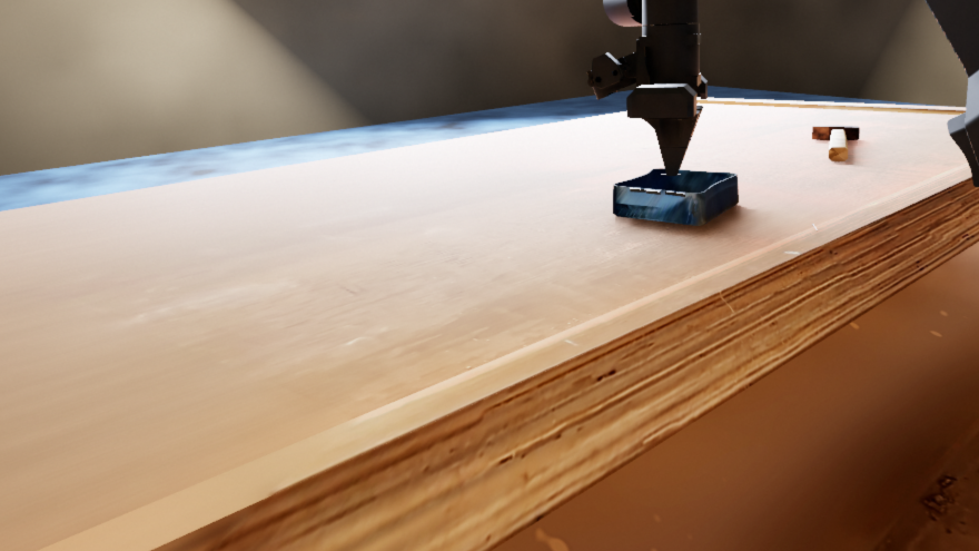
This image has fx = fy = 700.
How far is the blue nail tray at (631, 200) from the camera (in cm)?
77.8
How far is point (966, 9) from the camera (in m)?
0.378
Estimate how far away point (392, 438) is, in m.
0.345
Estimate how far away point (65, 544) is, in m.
0.281
